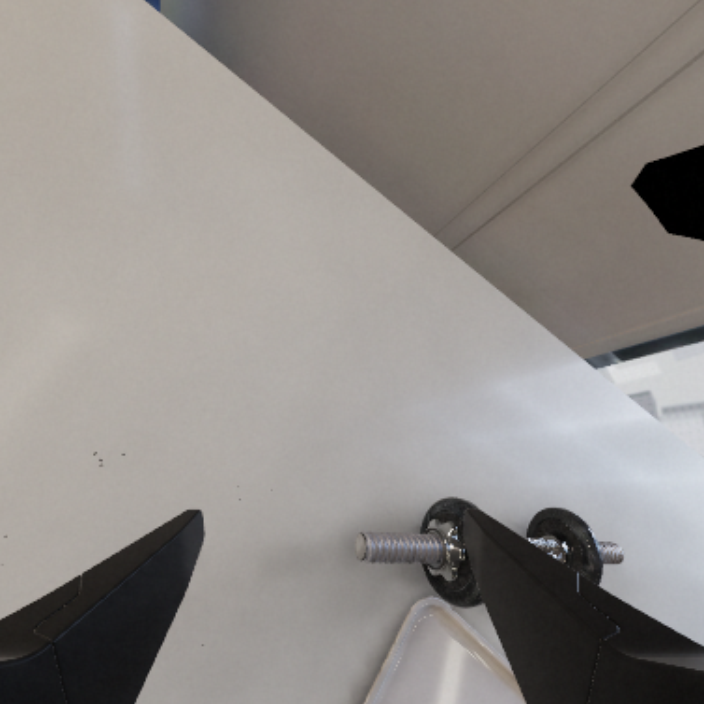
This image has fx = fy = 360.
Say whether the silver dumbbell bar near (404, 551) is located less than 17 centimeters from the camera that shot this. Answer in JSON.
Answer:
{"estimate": false}
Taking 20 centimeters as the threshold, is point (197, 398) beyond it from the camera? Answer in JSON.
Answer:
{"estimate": true}
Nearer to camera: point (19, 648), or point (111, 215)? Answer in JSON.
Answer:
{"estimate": "point (19, 648)"}
